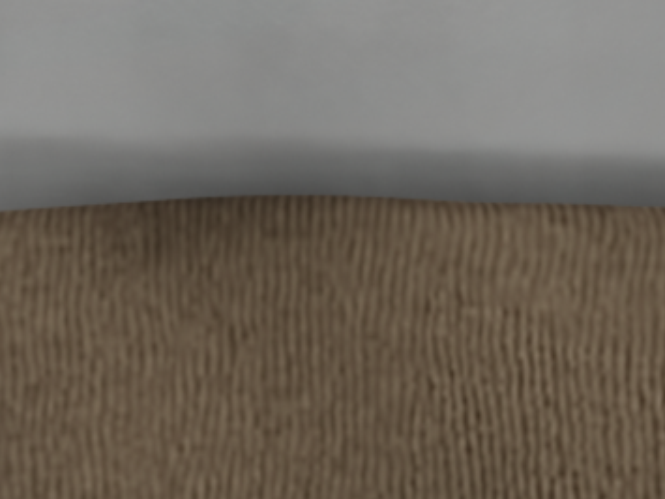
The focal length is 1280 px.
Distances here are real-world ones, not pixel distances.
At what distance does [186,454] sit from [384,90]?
0.076 meters

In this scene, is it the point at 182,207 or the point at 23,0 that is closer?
the point at 182,207

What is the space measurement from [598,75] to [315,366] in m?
0.074

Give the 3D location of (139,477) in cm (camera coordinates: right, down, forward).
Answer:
(-3.5, 4.1, 23.3)

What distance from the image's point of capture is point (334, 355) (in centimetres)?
22.7

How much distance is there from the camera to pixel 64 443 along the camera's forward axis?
0.758ft

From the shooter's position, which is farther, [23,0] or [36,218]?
[23,0]

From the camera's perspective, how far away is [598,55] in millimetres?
235

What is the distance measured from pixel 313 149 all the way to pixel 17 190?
5.9 centimetres

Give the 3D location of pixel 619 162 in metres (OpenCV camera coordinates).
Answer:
(0.053, -0.016, 0.234)

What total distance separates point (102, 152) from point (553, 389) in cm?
9.7

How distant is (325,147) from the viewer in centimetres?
24.2

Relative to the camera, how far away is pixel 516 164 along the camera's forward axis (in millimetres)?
237

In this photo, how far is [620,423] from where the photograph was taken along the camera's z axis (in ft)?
0.726

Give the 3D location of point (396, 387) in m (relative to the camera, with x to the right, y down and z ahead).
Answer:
(0.011, 0.024, 0.227)

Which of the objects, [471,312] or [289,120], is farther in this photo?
[289,120]

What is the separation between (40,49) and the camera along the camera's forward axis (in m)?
0.252

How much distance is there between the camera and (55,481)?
0.762 feet

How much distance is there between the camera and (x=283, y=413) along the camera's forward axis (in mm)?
230

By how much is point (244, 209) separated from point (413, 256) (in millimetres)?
31

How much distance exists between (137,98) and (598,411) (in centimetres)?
10.5
